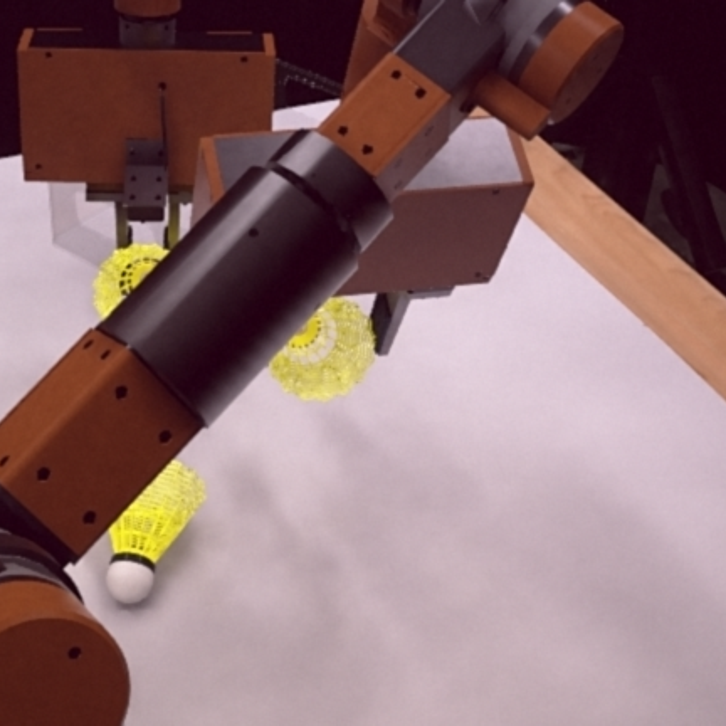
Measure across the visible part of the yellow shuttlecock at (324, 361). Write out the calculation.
Physical size ~ 6.1 cm
Edge pixels: (295, 393), (367, 316)
Size in pixels = sqrt((367 - 295)**2 + (393 - 316)**2) = 105 px
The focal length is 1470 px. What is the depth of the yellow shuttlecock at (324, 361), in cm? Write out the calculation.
Depth = focal length * physical size / size in pixels = 1470 * 6.1 / 105 = 85.4 cm
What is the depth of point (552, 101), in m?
0.559
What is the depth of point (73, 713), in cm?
45.3
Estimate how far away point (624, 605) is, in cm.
84.9
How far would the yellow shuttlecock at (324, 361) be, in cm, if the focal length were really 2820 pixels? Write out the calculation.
Depth = focal length * physical size / size in pixels = 2820 * 6.1 / 105 = 163.8 cm
